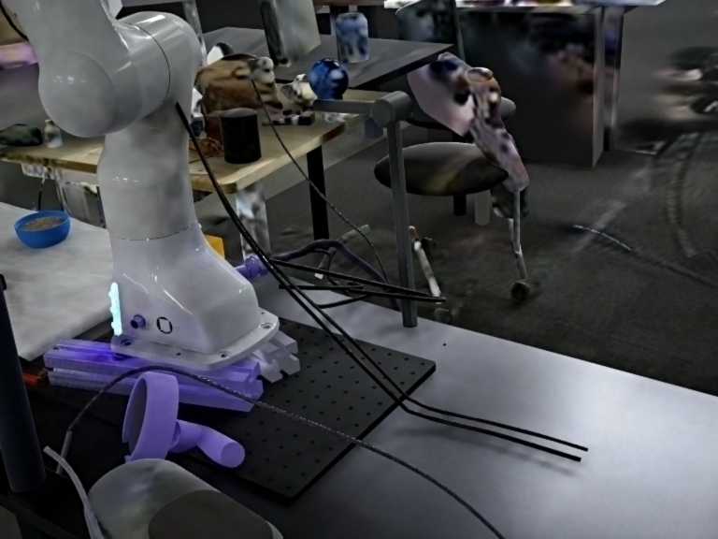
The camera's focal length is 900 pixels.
For this image, determine the depth of the black cylindrical container at (240,142). I need it in meters. Number only.
1.79
For this image, determine the depth of the blue bowl at (42,237). I need it in meters. Number only.
1.64
For this image, determine the depth of point (151,237). I need it in meters. Number only.
1.08
For this image, determine the depth of point (73,49). I need it in meters. Number only.
0.94
For this image, determine the depth of point (671,365). I need it in meters. Number only.
2.49
For this image, determine the depth of point (538,324). I need it in meters. Number only.
2.74
What's the depth to point (266,416) (meters)? Number only.
1.08
